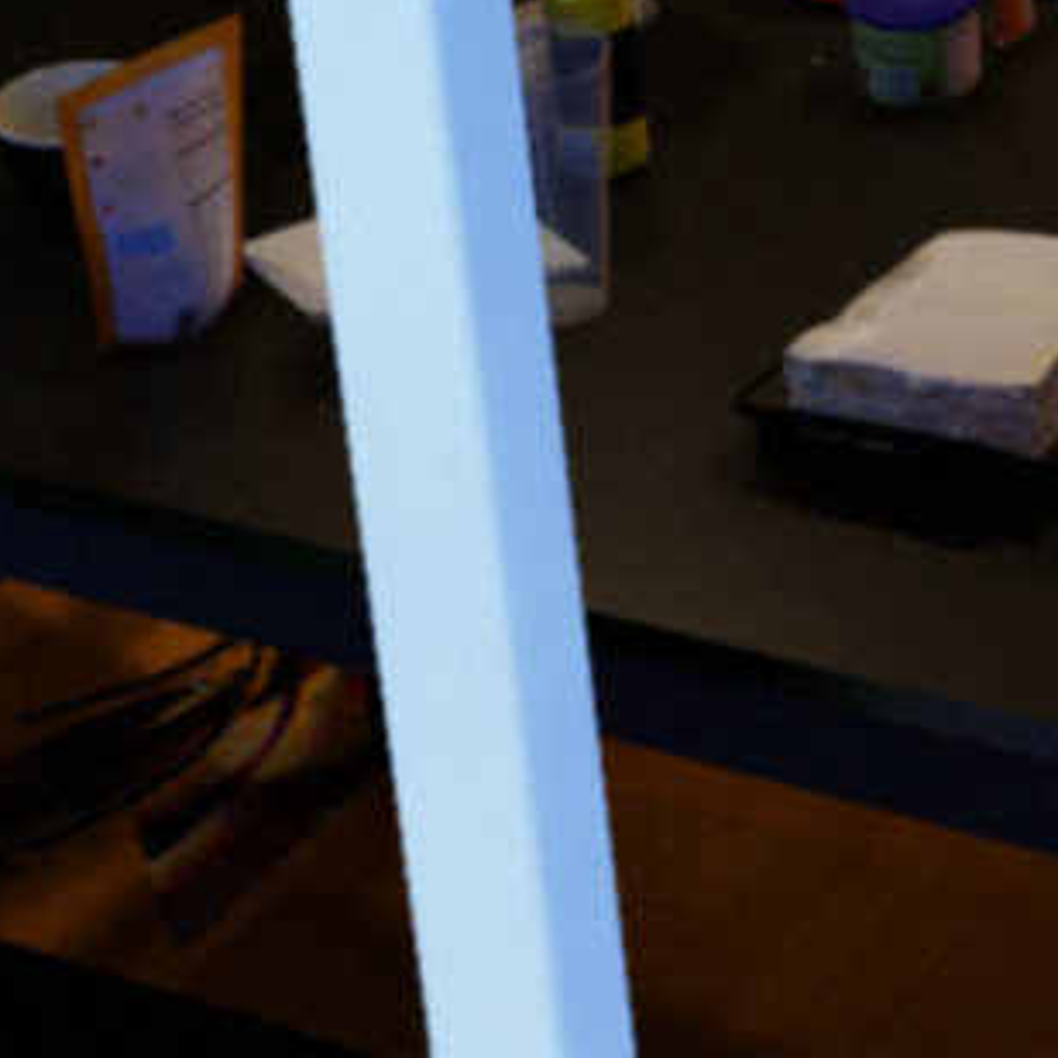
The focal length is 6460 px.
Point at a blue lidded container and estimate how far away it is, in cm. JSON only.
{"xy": [912, 63], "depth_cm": 411.8}
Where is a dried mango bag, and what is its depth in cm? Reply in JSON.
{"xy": [152, 290], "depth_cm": 394.8}
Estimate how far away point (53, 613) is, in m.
5.171
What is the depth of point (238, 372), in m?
3.931
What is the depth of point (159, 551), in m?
3.864
